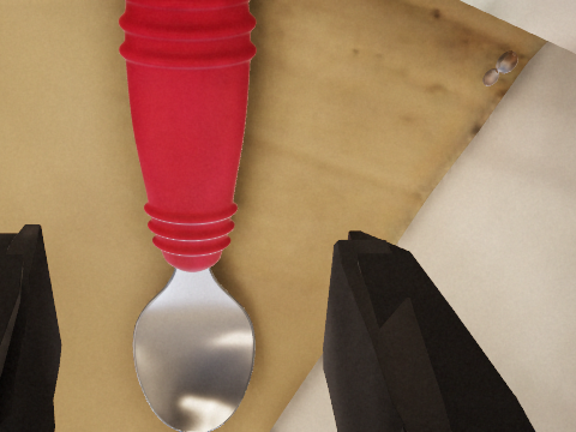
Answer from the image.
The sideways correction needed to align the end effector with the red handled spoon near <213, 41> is 0.3 cm to the right.
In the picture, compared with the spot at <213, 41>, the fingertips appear lower.
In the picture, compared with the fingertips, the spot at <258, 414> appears lower.
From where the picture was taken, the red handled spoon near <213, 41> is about 13.7 cm away.
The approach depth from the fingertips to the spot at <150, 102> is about 4.2 cm.
